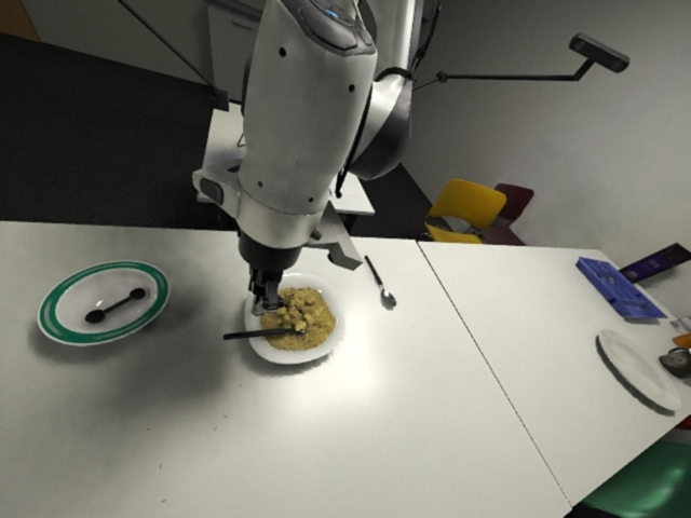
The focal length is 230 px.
Q: Determine whether the dark purple rectangle at (636,269) is positioned farther from the camera than the white oval bowl at (297,282). Yes or no?
A: Yes
Q: The point at (44,516) — depth? Report lengths in millimeters.
A: 271 mm
Q: Estimate the distance between the camera and the round plate at (648,379). Report lengths in millimeters.
A: 774 mm
Q: Distance between the black handled fork at (227,336) and the yellow chair at (465,196) please
Report lengths in millimeters.
A: 1565 mm
Q: From the camera's point of view, is the black handled fork at (227,336) more than 200 mm away? Yes or no?
A: Yes
Q: How far away from the viewer does the yellow chair at (465,196) sit? Report lengths in millimeters.
A: 1478 mm
Q: What's the distance between the dark purple rectangle at (636,269) and the black mug at (682,371)? Report lengths in millimeters.
A: 679 mm
